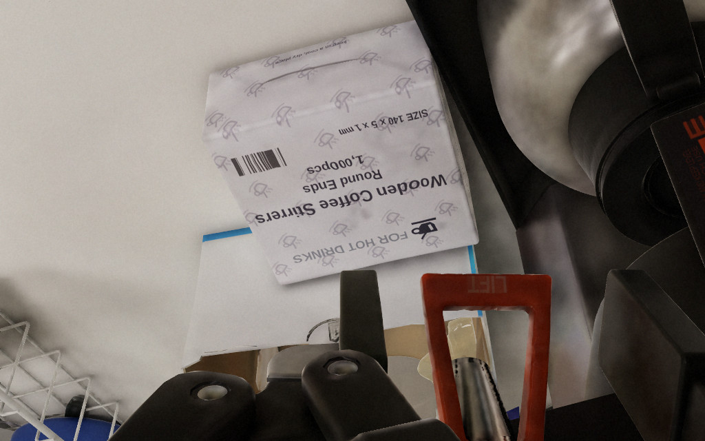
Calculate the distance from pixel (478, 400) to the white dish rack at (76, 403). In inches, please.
27.4

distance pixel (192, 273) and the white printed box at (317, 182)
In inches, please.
8.1

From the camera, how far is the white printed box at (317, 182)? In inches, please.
20.7

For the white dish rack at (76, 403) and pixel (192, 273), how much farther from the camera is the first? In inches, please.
4.6

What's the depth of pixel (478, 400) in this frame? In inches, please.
7.4

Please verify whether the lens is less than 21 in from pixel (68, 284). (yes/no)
No.

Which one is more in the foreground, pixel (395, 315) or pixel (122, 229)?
pixel (395, 315)

